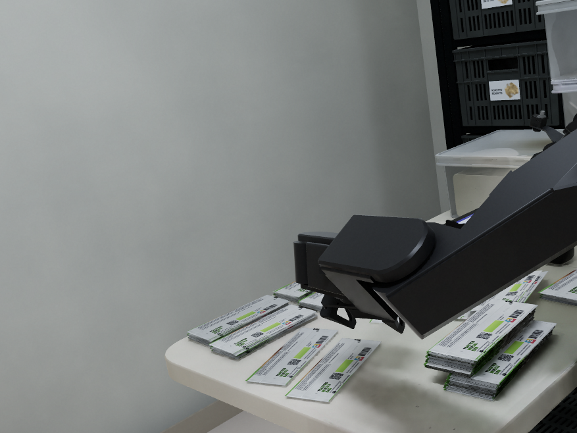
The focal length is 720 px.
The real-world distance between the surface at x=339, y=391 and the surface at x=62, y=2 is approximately 1.51 m.
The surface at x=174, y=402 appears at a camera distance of 2.46 m.
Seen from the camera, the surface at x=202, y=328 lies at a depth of 1.42 m.
